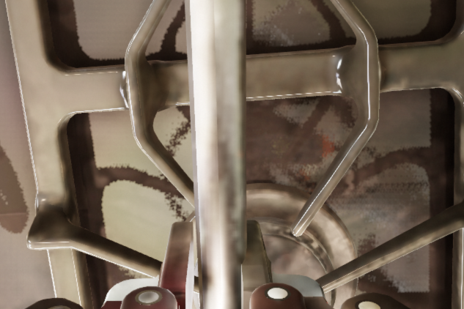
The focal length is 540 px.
how much the gripper must go left-right, up-down and front-back for touching the stovetop grate located at 351,66? (in inches) Right by 2.3 inches, then up by 1.7 inches, then forward by 3.5 inches.
how far do my fingers have to go to hit the spot at 349,62, each way
(in inches) Right by 2.3 inches, then up by 1.7 inches, then forward by 3.6 inches.
What distance lies between the spot at 1,244 and the tips of the gripper? (in inches) Around 7.8 inches.
How far is the spot at 4,201 displaced sideways from the gripper fingers? (in inches) Left by 4.8 inches.
How far must the end effector move forward until its tips are level with the spot at 4,201? (in inches) Around 5.3 inches.
